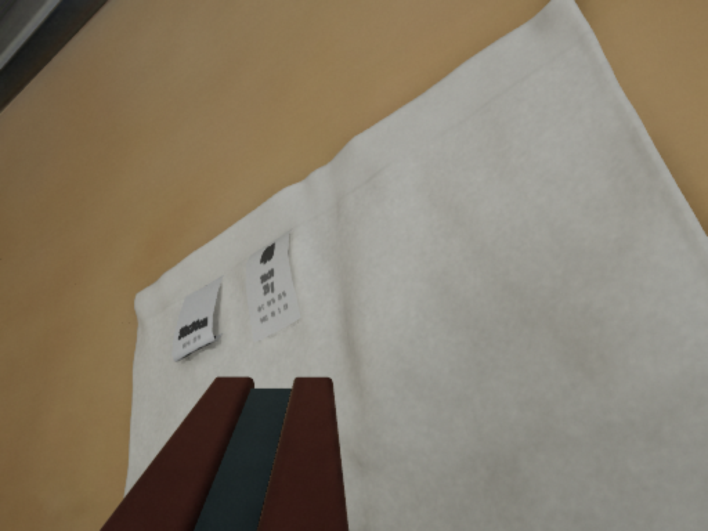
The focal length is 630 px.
Estimate the gripper-frame move that brings the fingertips to pixel (697, 123). In m, please. Answer in a sentence.
Answer: In the tool frame, pixel (697, 123) is offset from the fingertips by 0.116 m right, 0.040 m up and 0.139 m forward.
Break down the path from the hand to pixel (516, 24) into its three gripper-frame parts. In m, please. Answer in a sentence.
Answer: From the current fingertip position, pixel (516, 24) is reached by moving 0.076 m right, 0.081 m up and 0.211 m forward.
Robot, how far forward along the gripper's axis is pixel (524, 264) from your fingertips in m? Answer in a sentence.
Answer: Pixel (524, 264) lies ahead of the gripper tips, along the gripper axis, by 0.150 m.
Which way is pixel (524, 264) from the fingertips, left or right, and how far in m? Answer in a sentence.
Answer: Seen from the wrist camera, pixel (524, 264) is offset from the fingertips by 0.068 m right.
